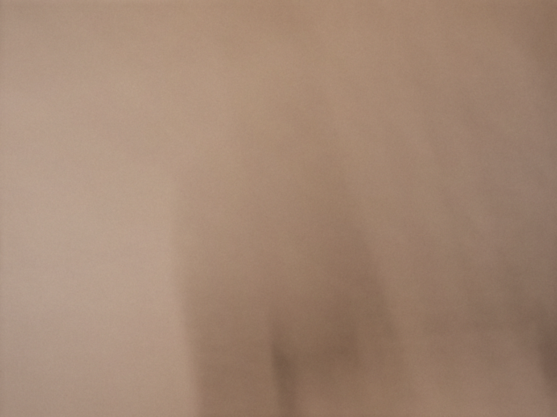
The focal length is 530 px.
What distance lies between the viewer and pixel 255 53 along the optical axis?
16.7 cm

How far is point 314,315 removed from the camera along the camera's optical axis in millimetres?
153

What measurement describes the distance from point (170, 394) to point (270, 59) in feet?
0.34

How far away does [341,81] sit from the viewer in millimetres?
165

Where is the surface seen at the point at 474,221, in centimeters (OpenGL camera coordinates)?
(5.8, -0.4, -15.7)

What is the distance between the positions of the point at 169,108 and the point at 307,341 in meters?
0.08

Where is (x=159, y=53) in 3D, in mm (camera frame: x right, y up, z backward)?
(-37, 49, -167)

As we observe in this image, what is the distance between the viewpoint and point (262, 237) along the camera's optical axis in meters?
0.16

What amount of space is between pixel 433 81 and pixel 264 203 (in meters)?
0.06

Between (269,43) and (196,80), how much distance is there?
26 millimetres

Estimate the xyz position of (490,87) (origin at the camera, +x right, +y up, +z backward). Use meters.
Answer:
(0.065, 0.037, -0.164)

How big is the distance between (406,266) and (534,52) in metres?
0.08

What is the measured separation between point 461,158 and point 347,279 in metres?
0.05

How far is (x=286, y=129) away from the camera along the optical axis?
0.533 ft

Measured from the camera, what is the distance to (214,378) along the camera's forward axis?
151 mm

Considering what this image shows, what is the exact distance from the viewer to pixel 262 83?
16.5cm

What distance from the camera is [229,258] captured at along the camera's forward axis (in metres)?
0.16

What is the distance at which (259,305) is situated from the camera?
154 mm
